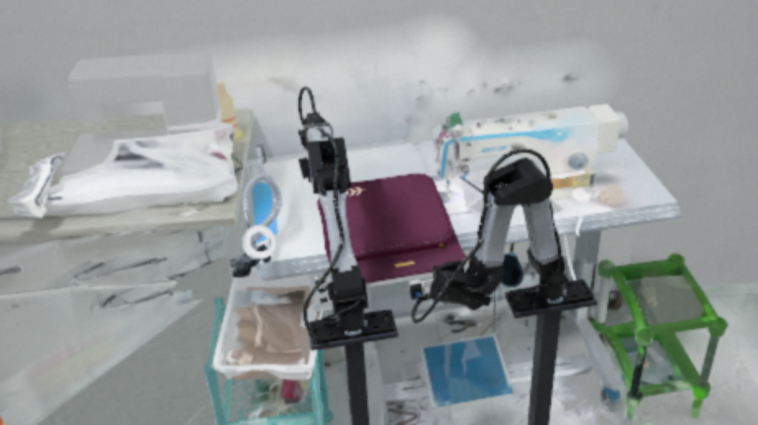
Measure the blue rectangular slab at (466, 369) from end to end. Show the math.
Real span ~ 28.0 cm
Edges: (425, 378), (505, 362)
Span in pixels = sqrt((505 - 425)**2 + (378 - 362)**2) = 82 px
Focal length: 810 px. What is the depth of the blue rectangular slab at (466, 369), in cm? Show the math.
Distance from the camera = focal length * real span / span in pixels = 810 * 28.0 / 82 = 276.6 cm
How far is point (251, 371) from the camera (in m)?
2.094
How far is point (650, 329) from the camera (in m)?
2.436
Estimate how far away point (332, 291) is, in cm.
189.3
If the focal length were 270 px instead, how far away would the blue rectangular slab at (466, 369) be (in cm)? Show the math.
Distance from the camera = focal length * real span / span in pixels = 270 * 28.0 / 82 = 92.2 cm
